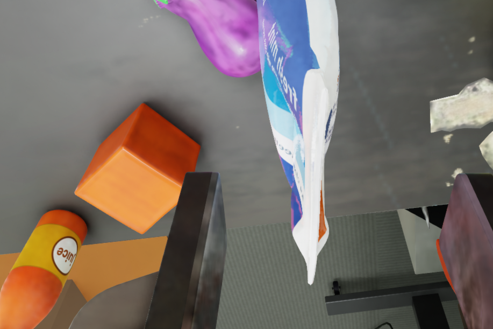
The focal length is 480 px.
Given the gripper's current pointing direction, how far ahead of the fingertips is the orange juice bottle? About 9.0 cm.
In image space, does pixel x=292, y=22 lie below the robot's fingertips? No.
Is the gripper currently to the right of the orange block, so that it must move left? Yes.
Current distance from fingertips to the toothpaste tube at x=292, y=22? About 4.8 cm.
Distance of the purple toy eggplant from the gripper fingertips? About 14.3 cm.
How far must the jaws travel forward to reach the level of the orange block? About 12.2 cm.
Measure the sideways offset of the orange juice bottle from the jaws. Left 16.6 cm.
